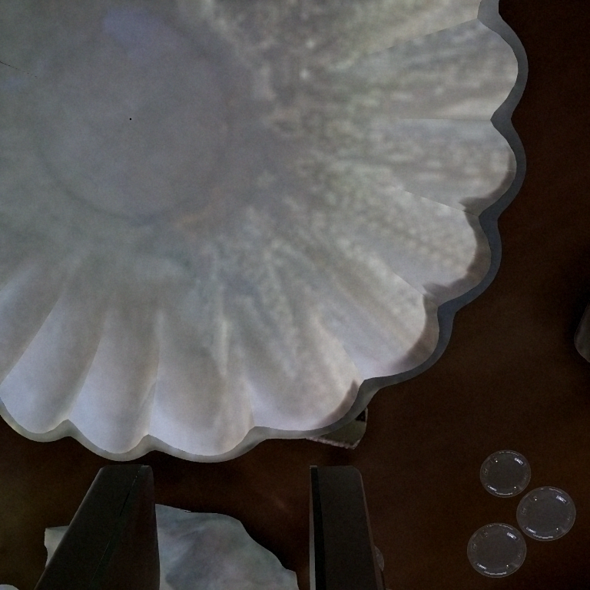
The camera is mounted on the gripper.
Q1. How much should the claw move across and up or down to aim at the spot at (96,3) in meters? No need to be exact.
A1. Left: 0.04 m, up: 0.08 m

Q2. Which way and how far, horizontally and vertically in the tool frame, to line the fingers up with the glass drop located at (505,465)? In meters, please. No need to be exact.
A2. Right: 0.07 m, down: 0.05 m

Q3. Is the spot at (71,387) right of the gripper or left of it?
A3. Left

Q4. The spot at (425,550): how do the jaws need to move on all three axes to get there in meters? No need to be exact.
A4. Right: 0.05 m, down: 0.08 m, forward: 0.11 m

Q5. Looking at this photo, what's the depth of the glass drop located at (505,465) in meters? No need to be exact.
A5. About 0.21 m

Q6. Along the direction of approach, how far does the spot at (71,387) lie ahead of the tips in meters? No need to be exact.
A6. About 0.06 m

